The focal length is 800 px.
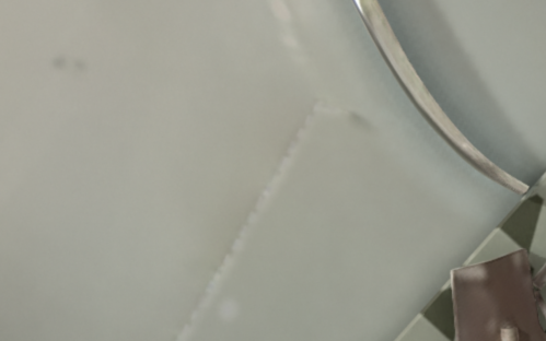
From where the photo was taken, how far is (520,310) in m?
0.153

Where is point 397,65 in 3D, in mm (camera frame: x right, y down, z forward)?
(24, -20, 154)

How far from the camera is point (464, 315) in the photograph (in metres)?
0.153

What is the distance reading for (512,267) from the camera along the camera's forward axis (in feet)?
0.504

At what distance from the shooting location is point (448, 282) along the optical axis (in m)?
0.159

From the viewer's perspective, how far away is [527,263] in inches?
6.04

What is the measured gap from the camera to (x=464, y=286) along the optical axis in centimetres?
15.4

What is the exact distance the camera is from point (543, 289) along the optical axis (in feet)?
0.511

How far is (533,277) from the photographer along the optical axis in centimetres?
15.6

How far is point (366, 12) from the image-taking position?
157mm

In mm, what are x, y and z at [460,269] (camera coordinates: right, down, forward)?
(36, 19, 154)
